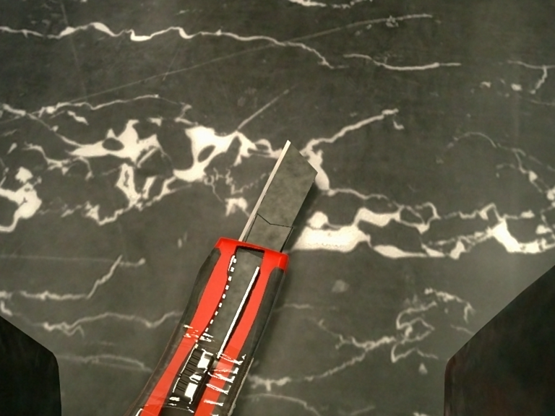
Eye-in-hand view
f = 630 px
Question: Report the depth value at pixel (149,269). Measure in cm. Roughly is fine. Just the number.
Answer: 27

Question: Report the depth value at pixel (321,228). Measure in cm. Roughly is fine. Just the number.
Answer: 27

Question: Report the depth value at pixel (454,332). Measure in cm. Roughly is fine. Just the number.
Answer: 25

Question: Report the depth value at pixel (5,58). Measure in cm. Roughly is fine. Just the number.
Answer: 31

